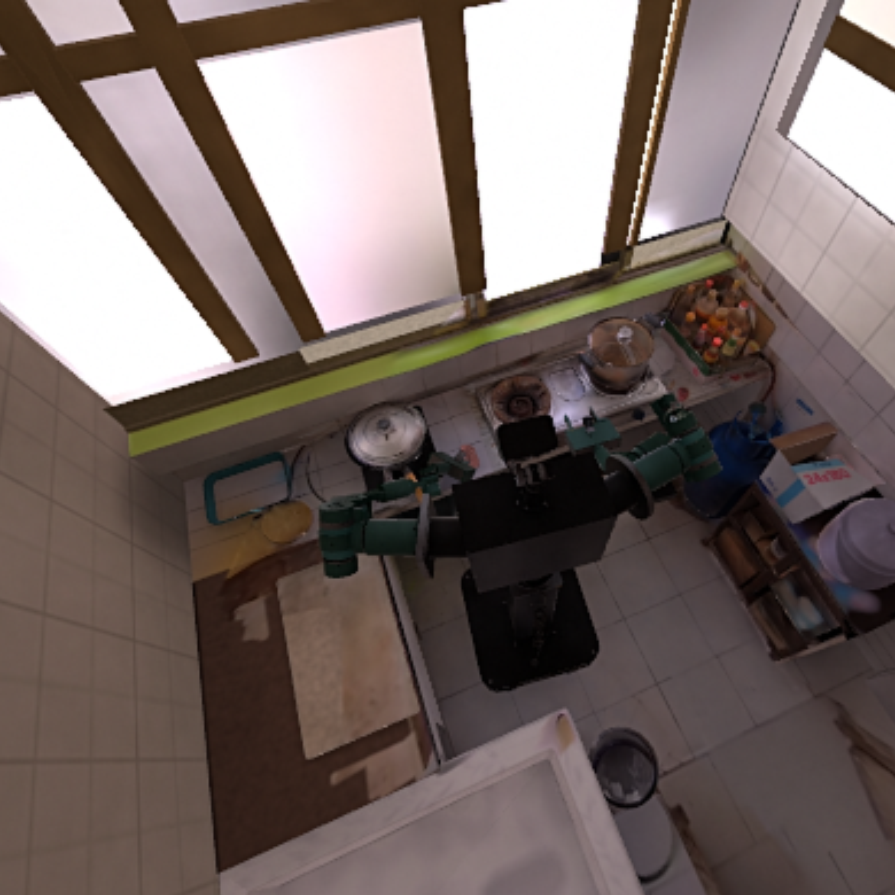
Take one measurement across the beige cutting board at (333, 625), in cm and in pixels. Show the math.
Real size ≈ 57.5 cm
Edges: (317, 564), (363, 736)
Size in pixels = √((363 − 317)² + (736 − 564)²) = 178 px
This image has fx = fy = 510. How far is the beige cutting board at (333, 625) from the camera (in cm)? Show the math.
Distance = focal length × real size / size in pixels = 510 × 57.5 / 178 = 164.7 cm
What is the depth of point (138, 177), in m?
1.199
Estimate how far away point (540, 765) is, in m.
1.647
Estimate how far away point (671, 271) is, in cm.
209.6
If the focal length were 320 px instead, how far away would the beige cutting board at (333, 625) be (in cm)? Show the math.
Distance = focal length × real size / size in pixels = 320 × 57.5 / 178 = 103.4 cm
